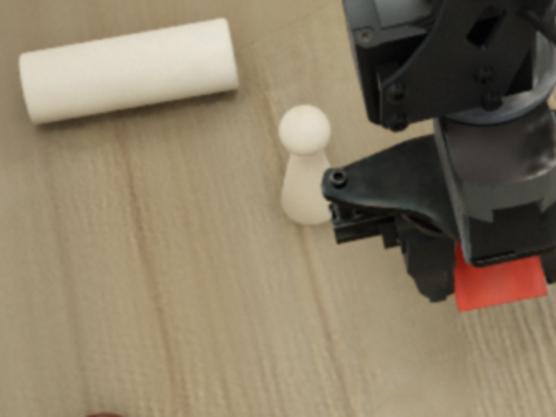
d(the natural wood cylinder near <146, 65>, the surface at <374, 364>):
16.0 cm
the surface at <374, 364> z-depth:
56.7 cm
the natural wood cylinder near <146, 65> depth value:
61.5 cm
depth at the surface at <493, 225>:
39.9 cm
